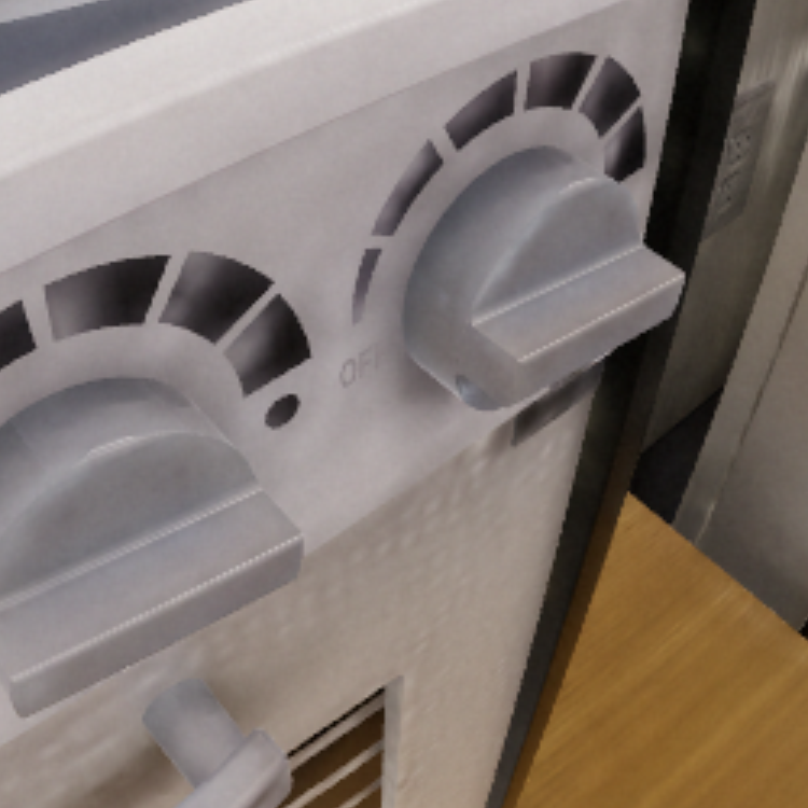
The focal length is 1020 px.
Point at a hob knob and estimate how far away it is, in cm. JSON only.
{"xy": [502, 331], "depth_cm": 13.2}
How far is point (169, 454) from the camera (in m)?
0.108
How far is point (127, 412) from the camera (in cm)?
10.7
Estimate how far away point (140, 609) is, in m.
0.105
